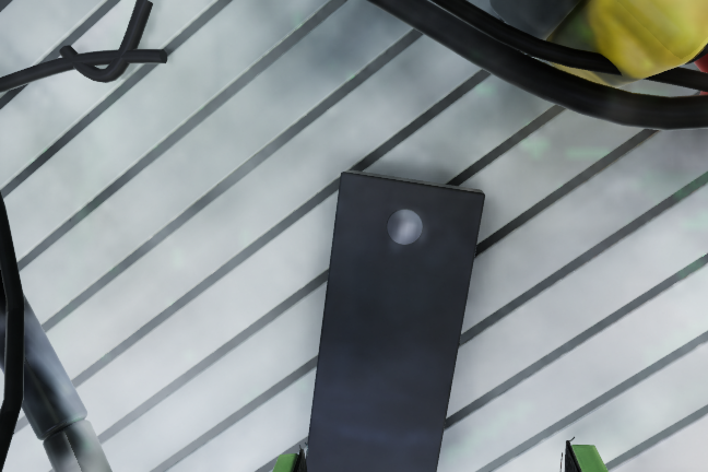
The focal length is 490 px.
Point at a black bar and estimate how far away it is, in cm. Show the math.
Position in the image: (419, 276)
Edges: (322, 319), (459, 337)
Apparent size = √((459 - 322)² + (337 - 319)²) = 138 px
Real size ≈ 5.8 cm
Distance from the camera = focal length × real size / apparent size = 490 × 5.8 / 138 = 20.6 cm
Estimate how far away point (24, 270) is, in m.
0.236
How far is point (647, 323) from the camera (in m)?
0.219
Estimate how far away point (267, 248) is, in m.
0.226
